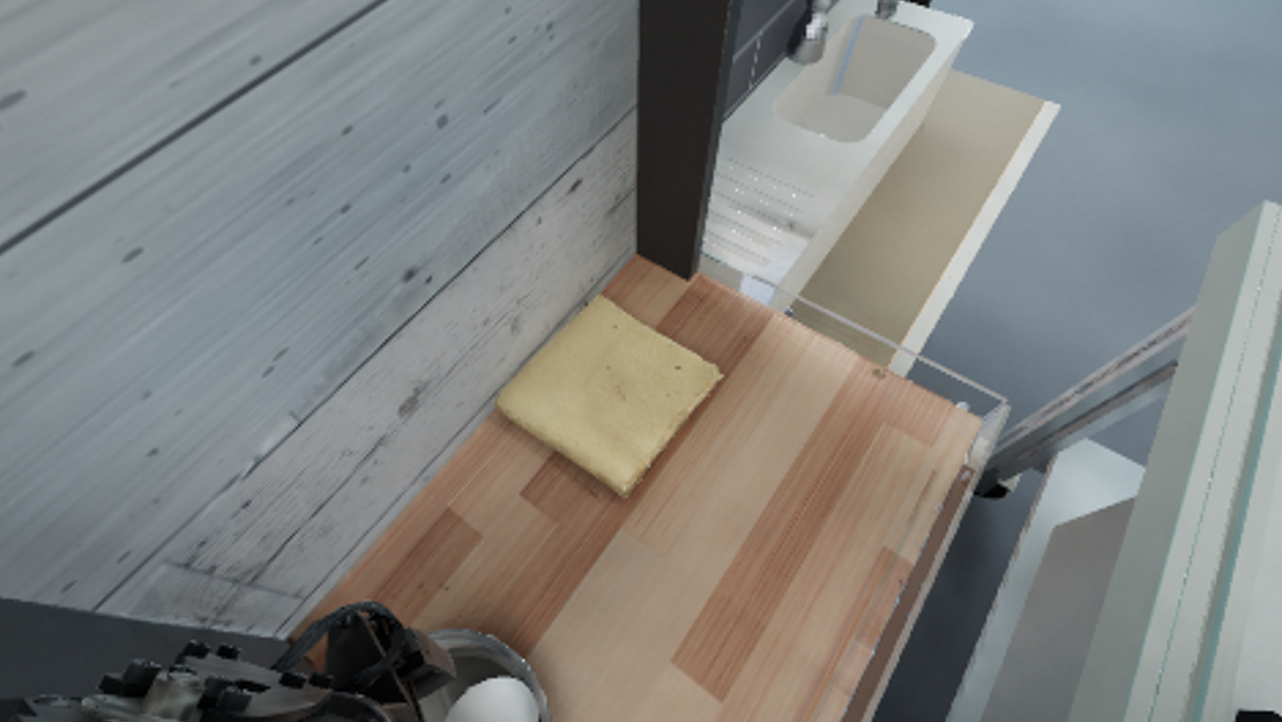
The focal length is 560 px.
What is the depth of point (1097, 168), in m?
1.121
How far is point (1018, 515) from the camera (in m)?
0.814
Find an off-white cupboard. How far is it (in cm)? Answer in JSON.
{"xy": [917, 343], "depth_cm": 45.1}
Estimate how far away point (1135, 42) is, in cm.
129.7
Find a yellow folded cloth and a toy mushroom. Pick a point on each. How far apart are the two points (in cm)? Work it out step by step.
Yellow folded cloth: pixel (608, 381), depth ≈ 35.2 cm
Toy mushroom: pixel (485, 715), depth ≈ 24.1 cm
Offset in the image plane ≈ 15.5 cm
Depth offset = 35.2 - 24.1 = 11.1 cm
Straight-line distance = √(offset in the image plane² + depth offset²) = √(15.5² + 11.1²) = 19.1 cm
